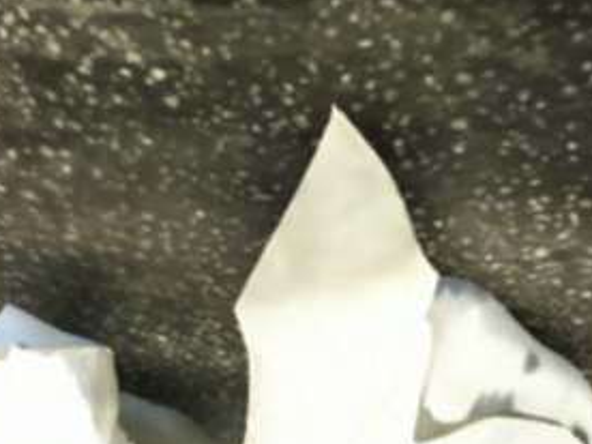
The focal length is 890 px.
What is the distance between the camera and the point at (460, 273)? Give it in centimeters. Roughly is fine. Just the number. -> 20
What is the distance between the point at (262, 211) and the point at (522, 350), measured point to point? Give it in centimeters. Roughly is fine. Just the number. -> 6
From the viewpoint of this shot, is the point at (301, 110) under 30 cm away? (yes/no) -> yes
